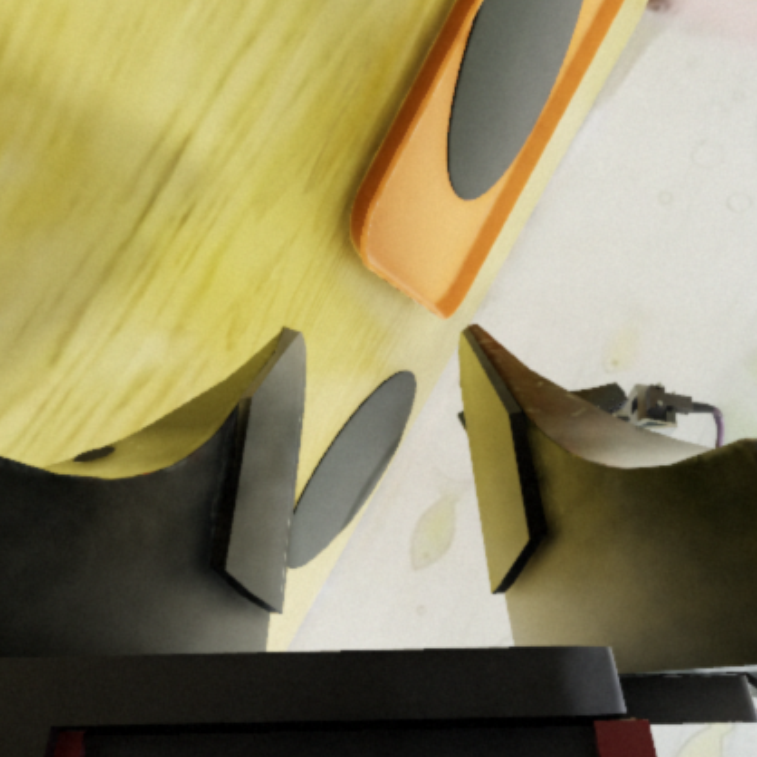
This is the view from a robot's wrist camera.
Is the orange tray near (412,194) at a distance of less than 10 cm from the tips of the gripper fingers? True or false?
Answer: False
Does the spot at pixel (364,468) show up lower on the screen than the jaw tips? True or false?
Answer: True.
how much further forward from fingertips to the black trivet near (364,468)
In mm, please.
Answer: 82 mm.
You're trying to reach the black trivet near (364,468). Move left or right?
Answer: Left, judging by the image.
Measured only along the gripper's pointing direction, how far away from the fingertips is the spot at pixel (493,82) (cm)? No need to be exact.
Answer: Approximately 20 cm.
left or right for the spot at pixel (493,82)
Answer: I'd say right.
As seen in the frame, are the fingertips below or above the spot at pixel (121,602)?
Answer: In the frame, the fingertips are above the spot at pixel (121,602).
